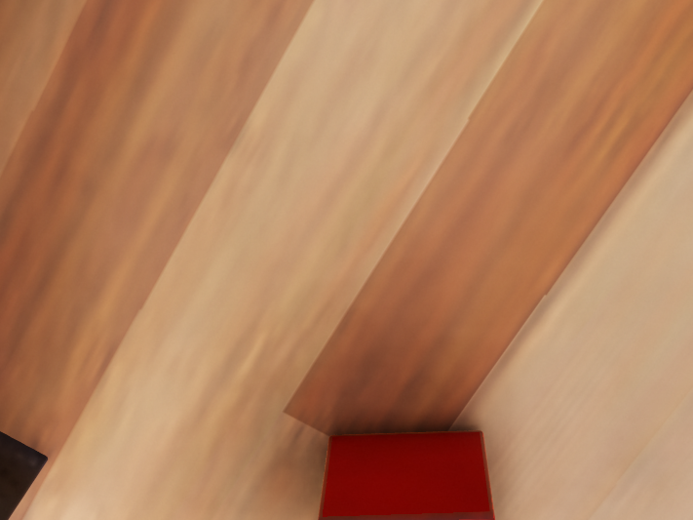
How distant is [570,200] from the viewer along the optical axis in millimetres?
174

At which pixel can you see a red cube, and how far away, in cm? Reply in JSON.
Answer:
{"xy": [385, 498], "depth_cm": 16.9}

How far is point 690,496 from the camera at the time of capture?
192 mm

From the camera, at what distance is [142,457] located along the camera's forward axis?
19.5 centimetres

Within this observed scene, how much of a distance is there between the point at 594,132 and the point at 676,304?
0.035 metres

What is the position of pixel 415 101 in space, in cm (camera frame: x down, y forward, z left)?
(-2.5, 17.0, -1.1)

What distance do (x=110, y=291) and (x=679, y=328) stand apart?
0.100 meters

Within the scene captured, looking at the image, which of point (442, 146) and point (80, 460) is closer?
point (442, 146)

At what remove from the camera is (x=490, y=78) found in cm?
16.8

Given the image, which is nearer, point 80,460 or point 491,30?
point 491,30

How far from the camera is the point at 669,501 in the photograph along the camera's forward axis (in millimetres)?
192

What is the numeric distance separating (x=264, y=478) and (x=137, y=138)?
6.7cm

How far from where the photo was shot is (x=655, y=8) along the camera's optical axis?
16.2 cm

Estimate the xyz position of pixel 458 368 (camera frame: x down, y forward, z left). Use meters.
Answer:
(0.019, 0.185, -0.020)

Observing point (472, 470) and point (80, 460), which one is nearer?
point (472, 470)

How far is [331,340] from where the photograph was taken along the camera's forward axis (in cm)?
18.5

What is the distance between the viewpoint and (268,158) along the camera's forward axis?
0.174 m
